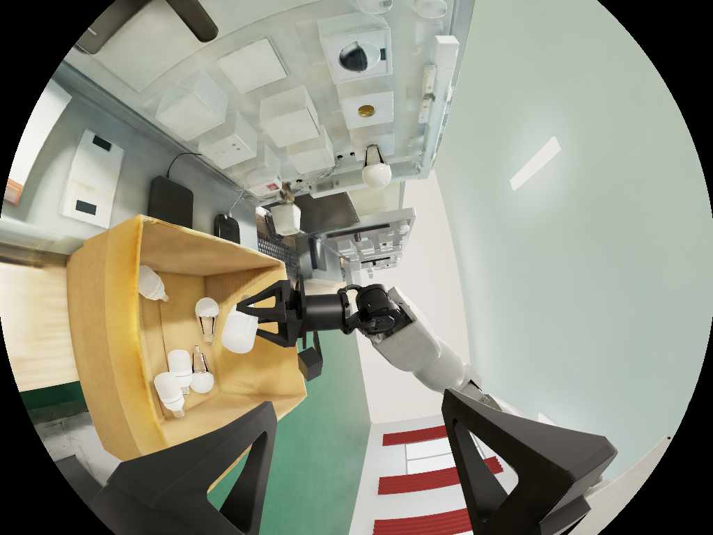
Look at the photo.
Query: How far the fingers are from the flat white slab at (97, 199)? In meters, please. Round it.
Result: Something like 0.44 meters.
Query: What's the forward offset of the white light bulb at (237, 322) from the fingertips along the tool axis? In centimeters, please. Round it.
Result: I'd say 20 centimeters.
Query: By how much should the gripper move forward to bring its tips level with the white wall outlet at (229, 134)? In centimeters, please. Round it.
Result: Close to 31 centimeters.
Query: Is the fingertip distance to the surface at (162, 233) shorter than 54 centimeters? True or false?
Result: true
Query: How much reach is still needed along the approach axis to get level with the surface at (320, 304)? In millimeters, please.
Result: The surface at (320, 304): 253 millimeters.
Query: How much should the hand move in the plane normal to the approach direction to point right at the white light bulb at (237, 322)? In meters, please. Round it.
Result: It's 0.16 meters left and 0.05 meters down.
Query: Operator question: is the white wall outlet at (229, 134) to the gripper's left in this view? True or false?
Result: true
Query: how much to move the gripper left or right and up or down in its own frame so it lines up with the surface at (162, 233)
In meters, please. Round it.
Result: Aligning the claw with the surface at (162, 233) in gripper coordinates takes 0.23 meters left and 0.08 meters up.
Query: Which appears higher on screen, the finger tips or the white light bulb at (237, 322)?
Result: The white light bulb at (237, 322) is higher in the picture.
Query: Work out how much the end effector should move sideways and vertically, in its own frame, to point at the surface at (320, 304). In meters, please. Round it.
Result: Move the gripper 0.05 meters left and 0.04 meters down.
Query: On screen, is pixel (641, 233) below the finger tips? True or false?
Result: False.
